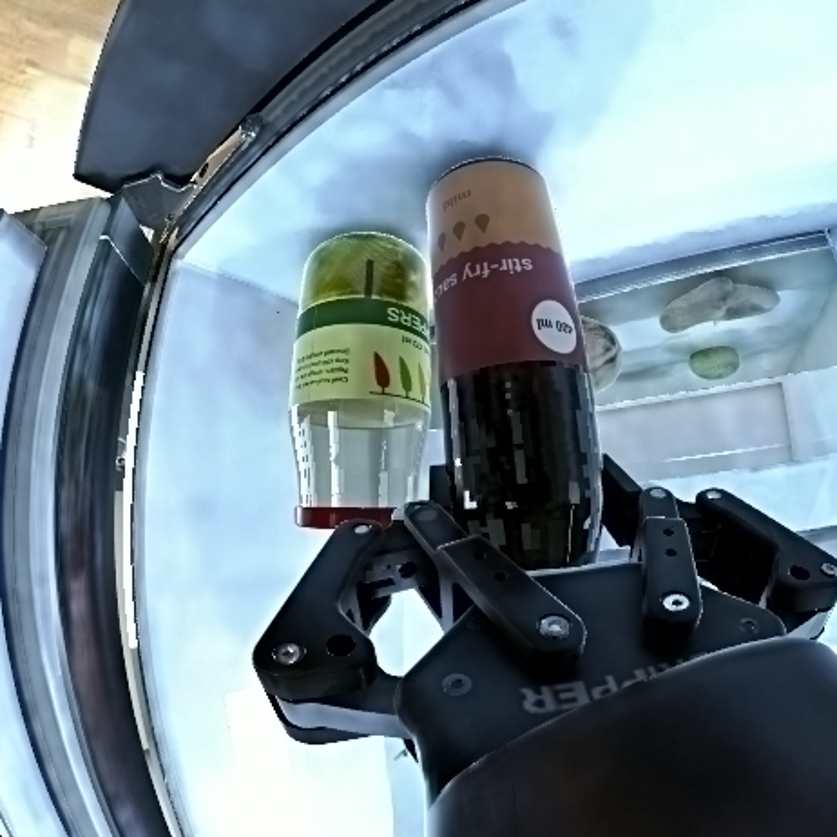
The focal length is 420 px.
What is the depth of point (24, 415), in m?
0.14
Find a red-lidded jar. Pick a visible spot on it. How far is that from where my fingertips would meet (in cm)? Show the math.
Where the fingertips would meet: at (518, 478), depth ≈ 16.9 cm
Red-lidded jar: at (357, 397), depth ≈ 18.7 cm
Forward = object depth − fingertip depth = 18.7 − 16.9 = 1.8 cm
Right of the fingertips ≈ -6.9 cm
Down from the fingertips ≈ -3.3 cm
Total distance = √(forward² + right² + down²) = √(1.8² + (-6.9)² + (-3.3)²) = 7.9 cm
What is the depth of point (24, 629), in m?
0.11
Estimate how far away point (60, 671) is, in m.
0.12
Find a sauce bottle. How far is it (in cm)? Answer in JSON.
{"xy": [528, 417], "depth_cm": 13.1}
